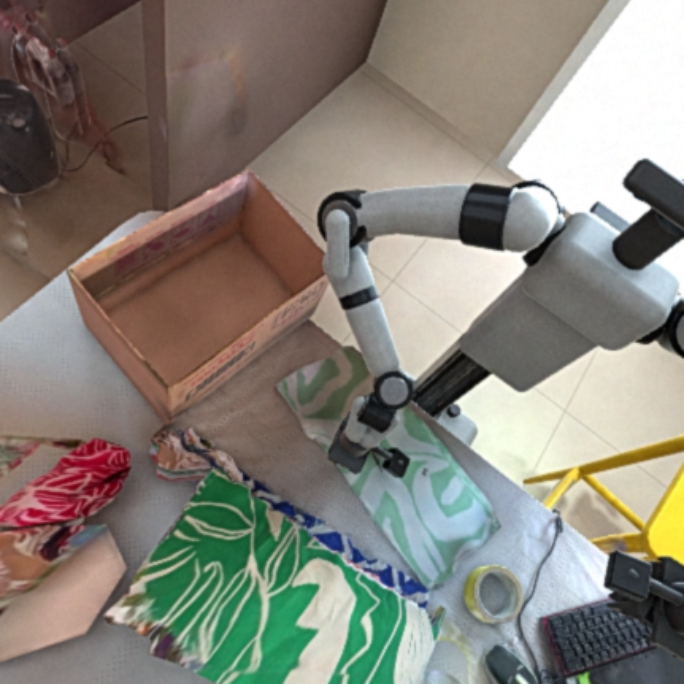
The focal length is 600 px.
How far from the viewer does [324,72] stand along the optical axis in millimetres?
2482

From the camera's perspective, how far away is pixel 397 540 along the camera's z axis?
45.72 inches

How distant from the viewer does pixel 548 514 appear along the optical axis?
1.27 meters

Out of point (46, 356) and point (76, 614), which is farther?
point (46, 356)

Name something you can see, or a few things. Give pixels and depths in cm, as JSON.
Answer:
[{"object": "brown cardboard box", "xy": [215, 283], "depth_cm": 128.5}]

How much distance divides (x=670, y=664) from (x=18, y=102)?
229.2cm

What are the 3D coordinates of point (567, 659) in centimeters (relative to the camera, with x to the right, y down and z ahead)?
(42.2, 59.5, 111.9)

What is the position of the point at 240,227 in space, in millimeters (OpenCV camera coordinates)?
(-225, -253, 1335)

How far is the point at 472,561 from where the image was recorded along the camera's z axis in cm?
118.6

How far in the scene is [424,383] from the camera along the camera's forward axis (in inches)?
65.08

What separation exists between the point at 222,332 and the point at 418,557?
59.5cm

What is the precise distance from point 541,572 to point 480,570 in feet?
0.51

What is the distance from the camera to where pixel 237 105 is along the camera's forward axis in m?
2.01

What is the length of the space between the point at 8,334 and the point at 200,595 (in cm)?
62.1

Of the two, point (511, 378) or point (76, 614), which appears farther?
point (511, 378)

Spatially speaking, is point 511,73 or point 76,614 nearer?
point 76,614

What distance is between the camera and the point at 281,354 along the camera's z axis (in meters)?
1.26

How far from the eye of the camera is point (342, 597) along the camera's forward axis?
993 millimetres
